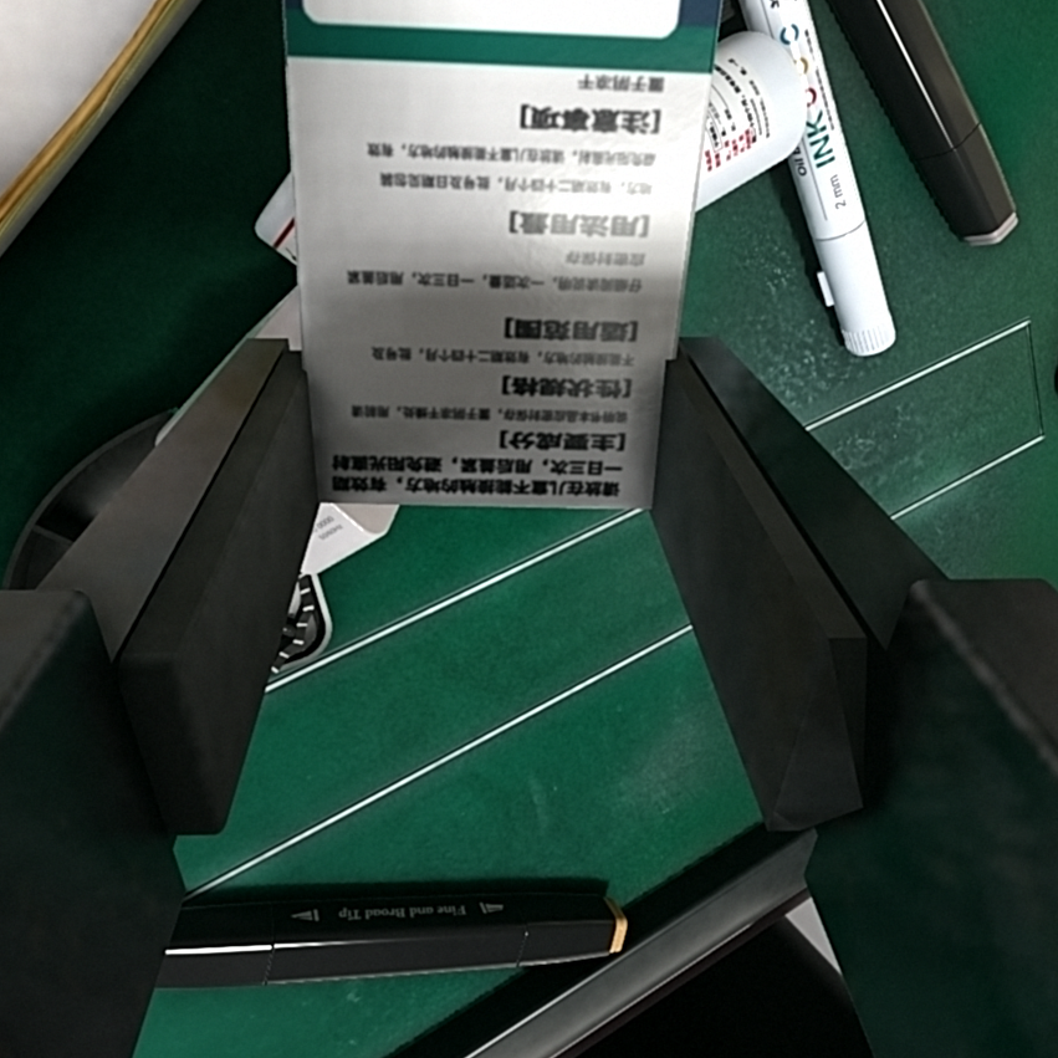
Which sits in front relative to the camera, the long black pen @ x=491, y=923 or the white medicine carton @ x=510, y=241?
Going with the white medicine carton.

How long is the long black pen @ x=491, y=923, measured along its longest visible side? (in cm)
7.4cm, roughly.

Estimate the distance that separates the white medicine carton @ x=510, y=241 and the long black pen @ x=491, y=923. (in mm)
Around 224mm.

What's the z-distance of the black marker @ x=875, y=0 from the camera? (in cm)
Around 21.4cm.

